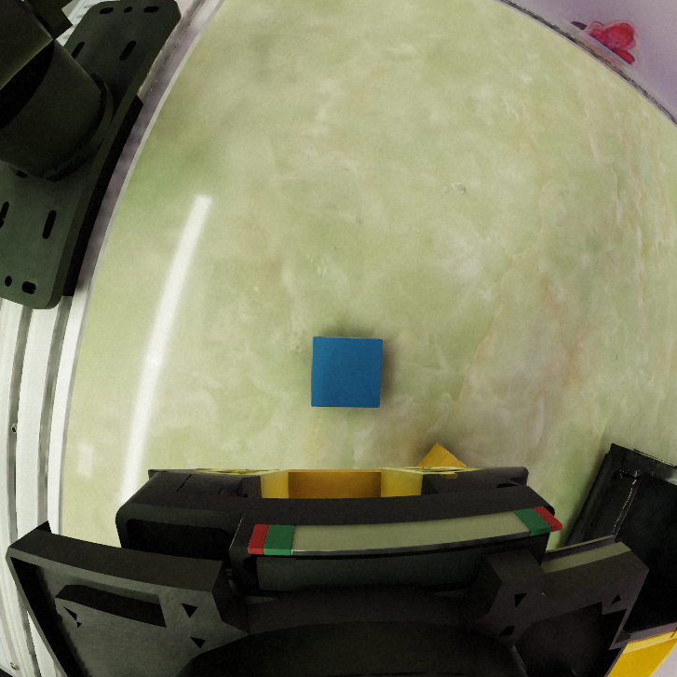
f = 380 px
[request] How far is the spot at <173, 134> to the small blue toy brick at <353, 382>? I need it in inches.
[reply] 7 in
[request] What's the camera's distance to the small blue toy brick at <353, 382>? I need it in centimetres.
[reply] 17 cm
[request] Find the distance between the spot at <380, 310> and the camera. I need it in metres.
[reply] 0.20 m
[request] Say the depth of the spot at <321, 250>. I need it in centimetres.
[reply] 19 cm
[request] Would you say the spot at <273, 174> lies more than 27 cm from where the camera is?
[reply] no
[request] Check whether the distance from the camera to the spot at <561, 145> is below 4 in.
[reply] no
